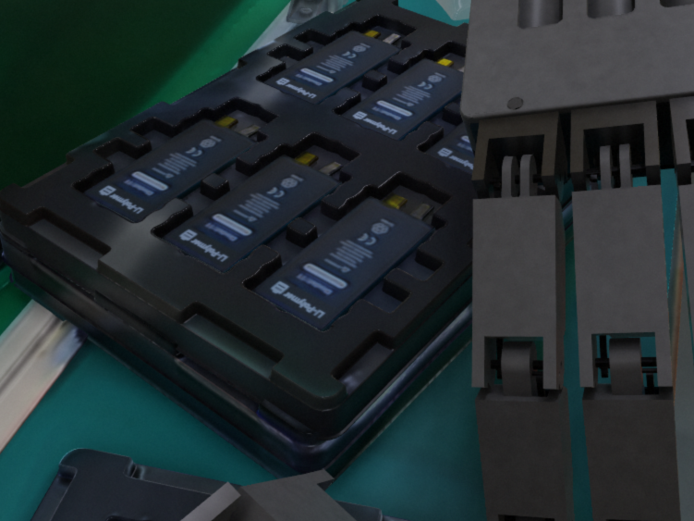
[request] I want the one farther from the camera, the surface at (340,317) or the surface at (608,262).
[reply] I'd go with the surface at (340,317).
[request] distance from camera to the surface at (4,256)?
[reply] That's 503 millimeters.
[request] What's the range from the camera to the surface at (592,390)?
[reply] Roughly 279 millimeters.
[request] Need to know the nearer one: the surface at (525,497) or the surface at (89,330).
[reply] The surface at (525,497), it seems.
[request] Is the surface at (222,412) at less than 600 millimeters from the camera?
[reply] yes
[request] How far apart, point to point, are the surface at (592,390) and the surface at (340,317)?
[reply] Straight line: 156 millimeters.
